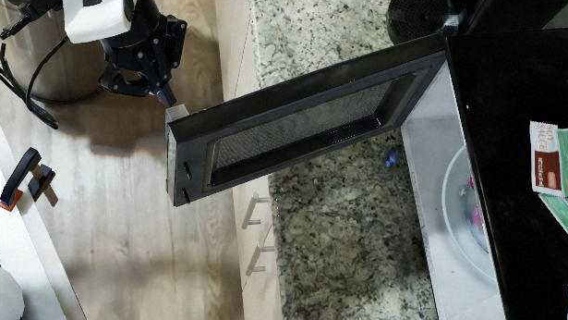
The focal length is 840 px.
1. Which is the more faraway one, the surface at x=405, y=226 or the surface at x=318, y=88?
The surface at x=405, y=226.
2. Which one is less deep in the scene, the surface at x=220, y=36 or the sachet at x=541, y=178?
The sachet at x=541, y=178.
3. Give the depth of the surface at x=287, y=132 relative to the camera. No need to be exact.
Approximately 1.18 m.
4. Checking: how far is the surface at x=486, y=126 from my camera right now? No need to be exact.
Approximately 1.06 m.
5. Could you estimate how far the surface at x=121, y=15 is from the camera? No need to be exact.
Approximately 0.83 m.
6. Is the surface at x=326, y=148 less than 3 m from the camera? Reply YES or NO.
YES.
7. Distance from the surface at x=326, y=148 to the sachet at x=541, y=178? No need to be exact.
Approximately 0.35 m.
